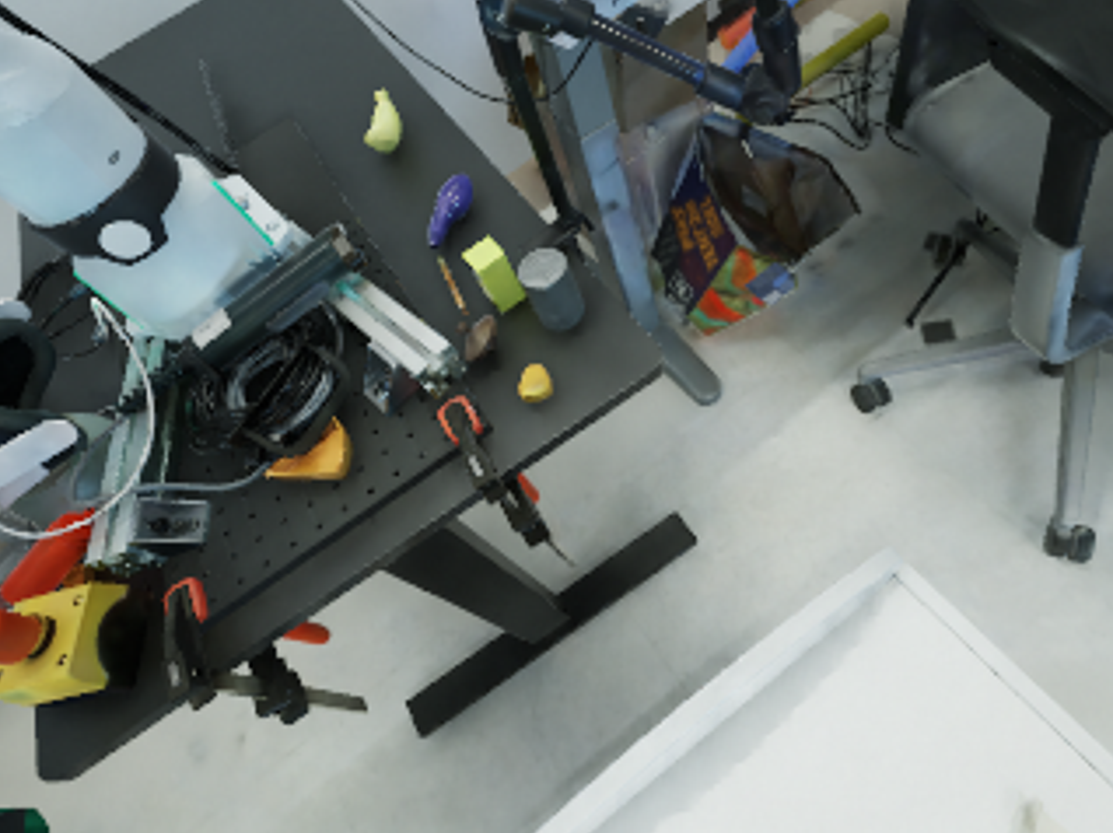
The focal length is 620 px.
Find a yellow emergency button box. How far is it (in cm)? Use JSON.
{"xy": [54, 642], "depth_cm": 47.4}
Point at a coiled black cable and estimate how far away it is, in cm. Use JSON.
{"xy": [218, 404], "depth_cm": 57.9}
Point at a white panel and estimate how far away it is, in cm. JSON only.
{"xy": [771, 649], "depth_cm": 26.1}
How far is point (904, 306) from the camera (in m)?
1.296
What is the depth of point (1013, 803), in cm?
25.7
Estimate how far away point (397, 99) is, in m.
0.820
